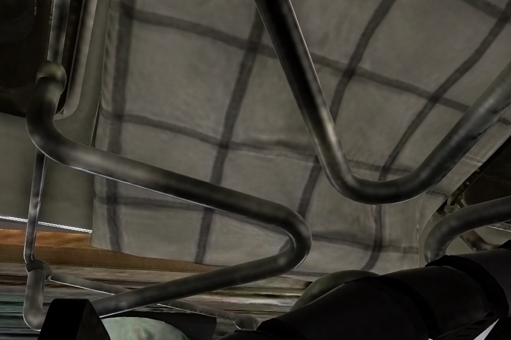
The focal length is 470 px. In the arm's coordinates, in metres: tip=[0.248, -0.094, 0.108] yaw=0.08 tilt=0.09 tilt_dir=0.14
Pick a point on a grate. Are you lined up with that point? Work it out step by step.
Grate: at (66, 154)
Going straight down, the gripper lands at: (271, 99)
Error right in the picture ~ -0.057 m
Error up in the picture ~ 0.011 m (measured parallel to the ground, though from here the point appears below the landing spot)
Picture right, in the arm's axes = (cos(yaw), sin(yaw)) = (cos(0.08), sin(0.08)) = (0.997, 0.080)
Picture up, in the arm's axes = (-sin(yaw), cos(yaw)) = (-0.080, 0.997)
Move = error right * picture right + error up * picture up = -0.057 * (0.997, 0.080) + 0.011 * (-0.080, 0.997) = (-0.058, 0.006) m
Goal = tip + move = (0.248, -0.094) + (-0.058, 0.006) = (0.190, -0.088) m
Distance to move = sqrt((-0.058)**2 + 0.006**2) = 0.058 m
Lined up (within 0.02 m)? 0.058 >= 0.02, so no
